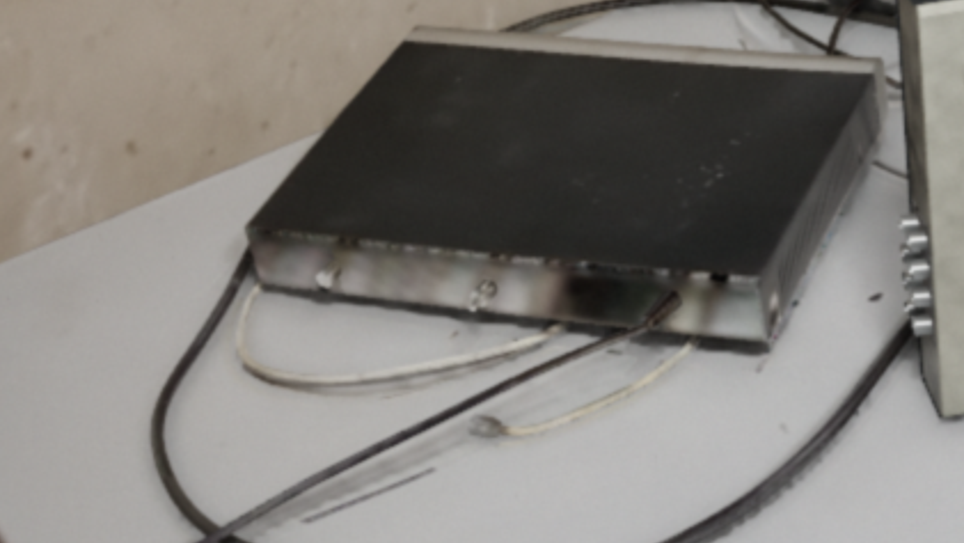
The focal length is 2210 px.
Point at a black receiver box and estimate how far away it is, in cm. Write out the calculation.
Pixel: (507, 124)
Endpoints: (300, 162), (844, 201)
Span in pixels = √((844 - 300)² + (201 - 162)²) = 545 px
True span ≈ 27.4 cm
Depth = focal length × true span / span in pixels = 2210 × 27.4 / 545 = 111.1 cm
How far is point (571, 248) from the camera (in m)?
1.01
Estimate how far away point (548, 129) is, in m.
1.11
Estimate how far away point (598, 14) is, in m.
1.38
